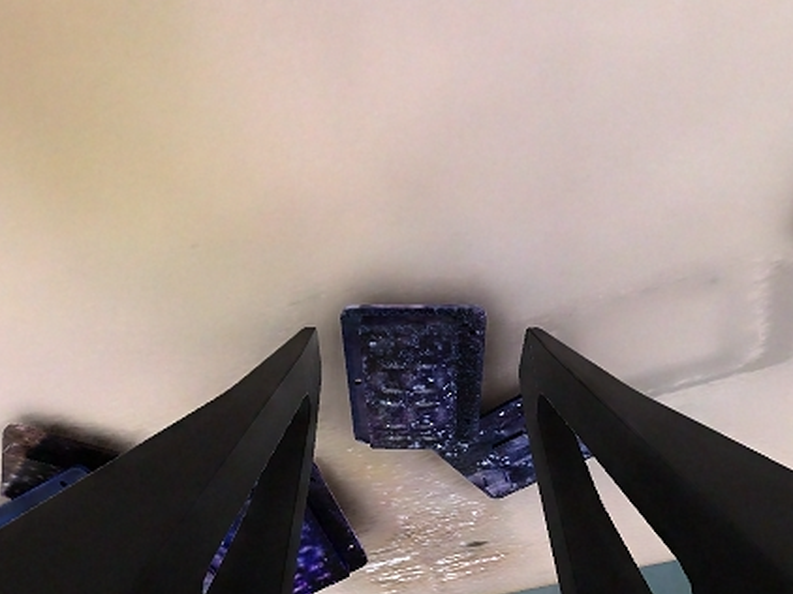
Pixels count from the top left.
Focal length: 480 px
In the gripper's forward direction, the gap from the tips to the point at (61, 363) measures 1.0 cm.
